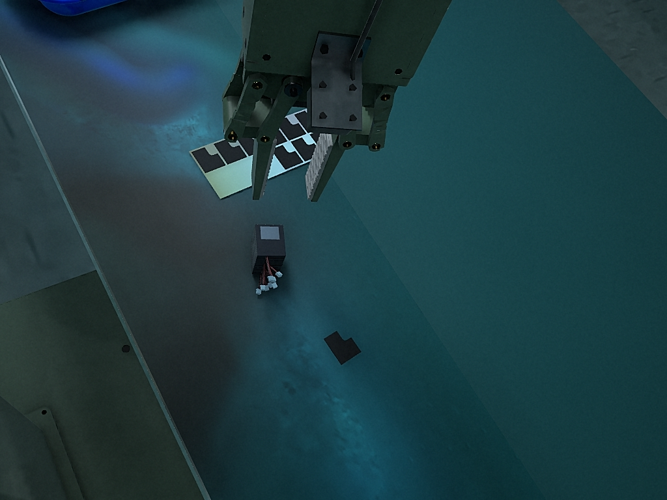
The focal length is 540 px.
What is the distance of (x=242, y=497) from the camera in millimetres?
403

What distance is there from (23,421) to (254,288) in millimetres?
373

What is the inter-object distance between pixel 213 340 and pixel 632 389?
0.410 metres

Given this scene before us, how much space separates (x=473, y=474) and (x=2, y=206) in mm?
1201

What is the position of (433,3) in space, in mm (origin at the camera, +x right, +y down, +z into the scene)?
(47, -117, 256)

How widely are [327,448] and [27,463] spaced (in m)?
0.345

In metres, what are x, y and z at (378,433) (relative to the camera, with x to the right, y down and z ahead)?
(0.037, 0.153, 0.450)

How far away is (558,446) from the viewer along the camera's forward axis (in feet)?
1.594

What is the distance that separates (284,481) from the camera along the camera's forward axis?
0.415m

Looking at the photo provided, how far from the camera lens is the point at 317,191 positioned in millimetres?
405

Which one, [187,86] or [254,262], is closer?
[254,262]

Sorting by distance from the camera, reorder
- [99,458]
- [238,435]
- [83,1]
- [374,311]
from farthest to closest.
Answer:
[99,458] > [83,1] > [374,311] > [238,435]

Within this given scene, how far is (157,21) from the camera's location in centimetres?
60.1

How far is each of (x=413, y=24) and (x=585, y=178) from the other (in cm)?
47.5

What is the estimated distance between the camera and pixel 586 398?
1.693 ft

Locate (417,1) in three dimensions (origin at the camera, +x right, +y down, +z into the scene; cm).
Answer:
(4.0, -11.7, 25.4)

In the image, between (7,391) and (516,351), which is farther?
(7,391)

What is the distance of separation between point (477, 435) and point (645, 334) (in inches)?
9.37

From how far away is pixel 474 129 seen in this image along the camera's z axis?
64.9 cm

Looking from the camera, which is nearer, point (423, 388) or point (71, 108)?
point (423, 388)

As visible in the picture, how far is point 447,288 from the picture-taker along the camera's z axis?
0.534 m

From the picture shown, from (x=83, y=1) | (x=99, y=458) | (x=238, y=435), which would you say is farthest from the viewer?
(x=99, y=458)

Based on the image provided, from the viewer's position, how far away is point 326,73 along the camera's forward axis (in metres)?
0.277
